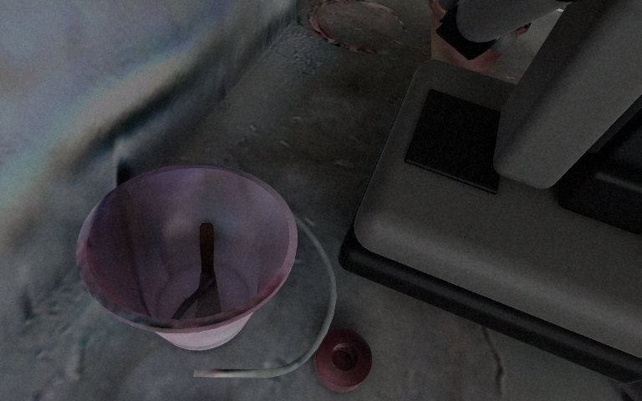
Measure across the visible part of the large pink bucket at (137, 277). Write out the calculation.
Actual span ≈ 24.6 cm
Edges: (162, 336), (272, 187)
Span in pixels = √((272 - 162)² + (336 - 187)²) = 185 px
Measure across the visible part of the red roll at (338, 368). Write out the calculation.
Actual span ≈ 9.0 cm
Edges: (327, 387), (359, 334)
Span in pixels = √((359 - 327)² + (387 - 334)²) = 62 px
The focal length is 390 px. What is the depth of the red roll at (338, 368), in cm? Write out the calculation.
Depth = focal length × actual span / span in pixels = 390 × 9.0 / 62 = 56.6 cm
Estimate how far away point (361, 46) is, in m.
1.15
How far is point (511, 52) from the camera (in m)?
1.23
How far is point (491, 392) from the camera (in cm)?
62.2
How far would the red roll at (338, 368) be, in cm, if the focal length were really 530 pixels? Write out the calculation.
Depth = focal length × actual span / span in pixels = 530 × 9.0 / 62 = 76.9 cm
